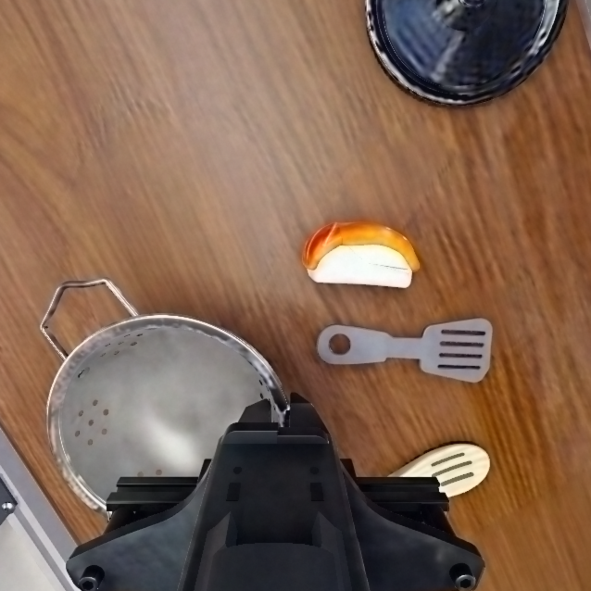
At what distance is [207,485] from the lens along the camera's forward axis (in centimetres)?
7.6

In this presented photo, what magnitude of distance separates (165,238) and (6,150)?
0.10 metres

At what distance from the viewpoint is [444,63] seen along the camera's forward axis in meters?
0.18

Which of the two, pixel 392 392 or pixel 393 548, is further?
pixel 392 392

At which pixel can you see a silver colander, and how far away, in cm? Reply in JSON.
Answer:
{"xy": [169, 362], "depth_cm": 17.4}

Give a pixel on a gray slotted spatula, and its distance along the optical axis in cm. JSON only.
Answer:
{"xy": [369, 339], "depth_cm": 21.7}

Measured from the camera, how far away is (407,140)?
0.640 ft

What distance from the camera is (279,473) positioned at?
0.257 ft

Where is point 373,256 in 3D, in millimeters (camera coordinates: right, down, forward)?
(37, -19, 181)

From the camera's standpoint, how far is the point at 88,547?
0.308 feet

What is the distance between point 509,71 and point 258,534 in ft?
0.74

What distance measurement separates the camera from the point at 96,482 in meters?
0.16

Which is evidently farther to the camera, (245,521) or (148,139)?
(148,139)

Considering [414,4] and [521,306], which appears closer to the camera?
[414,4]

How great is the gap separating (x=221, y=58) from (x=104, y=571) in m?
0.21

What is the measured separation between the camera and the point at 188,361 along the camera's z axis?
0.17 metres

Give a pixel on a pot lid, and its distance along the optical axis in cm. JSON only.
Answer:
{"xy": [435, 35], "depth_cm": 18.1}

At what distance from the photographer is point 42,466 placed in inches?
9.25

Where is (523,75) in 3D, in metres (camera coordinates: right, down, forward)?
(0.114, -0.110, 0.185)

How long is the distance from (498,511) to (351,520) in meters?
0.23
